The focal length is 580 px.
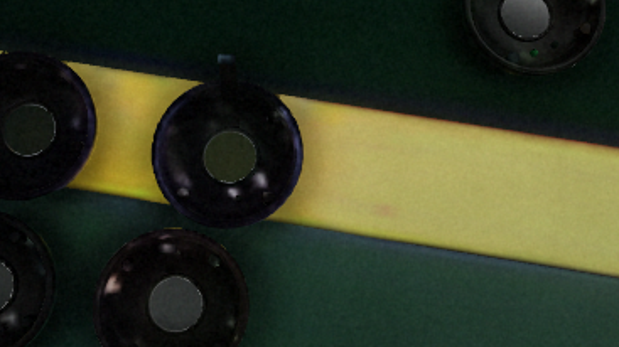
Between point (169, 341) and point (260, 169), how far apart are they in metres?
0.056

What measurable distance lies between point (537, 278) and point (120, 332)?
123 mm

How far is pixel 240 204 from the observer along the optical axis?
6.66 inches

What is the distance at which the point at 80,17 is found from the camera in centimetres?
18.2

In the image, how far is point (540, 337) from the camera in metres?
0.170

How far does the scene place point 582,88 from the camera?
0.184 metres

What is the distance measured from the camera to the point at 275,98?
167 mm

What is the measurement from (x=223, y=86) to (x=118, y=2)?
0.048 metres

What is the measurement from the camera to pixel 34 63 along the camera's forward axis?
170 millimetres

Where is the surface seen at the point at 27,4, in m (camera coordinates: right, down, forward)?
(-0.088, -0.053, 0.182)

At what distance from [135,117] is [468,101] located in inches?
4.03

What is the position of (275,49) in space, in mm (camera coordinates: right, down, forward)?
(-11, -39, 182)

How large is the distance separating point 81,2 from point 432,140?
0.385ft

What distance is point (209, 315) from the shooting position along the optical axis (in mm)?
165

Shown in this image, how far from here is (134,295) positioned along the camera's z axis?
0.542 feet

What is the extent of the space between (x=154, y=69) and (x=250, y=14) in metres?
0.035

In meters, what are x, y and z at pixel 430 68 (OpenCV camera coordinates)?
(0.038, -0.033, 0.183)

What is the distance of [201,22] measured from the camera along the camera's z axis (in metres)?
0.183
